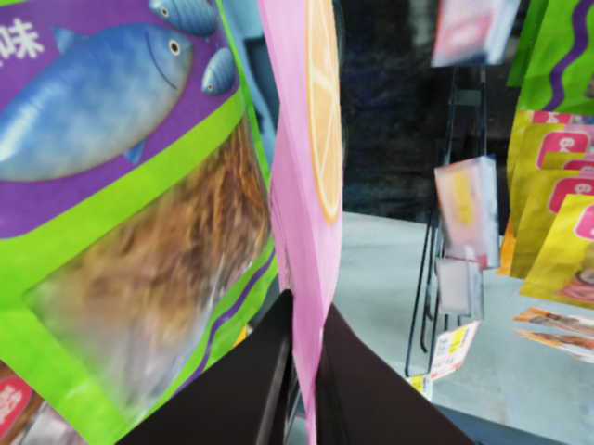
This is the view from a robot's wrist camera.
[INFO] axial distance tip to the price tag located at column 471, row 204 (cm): 14.8
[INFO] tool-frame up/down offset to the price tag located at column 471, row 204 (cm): 3.5 down
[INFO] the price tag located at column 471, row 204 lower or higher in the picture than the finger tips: higher
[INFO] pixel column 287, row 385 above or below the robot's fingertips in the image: below
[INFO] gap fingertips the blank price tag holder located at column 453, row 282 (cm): 23.6
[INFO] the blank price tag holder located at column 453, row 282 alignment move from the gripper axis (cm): 12.3 right; 11.5 down
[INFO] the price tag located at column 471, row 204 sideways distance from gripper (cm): 11.3 right
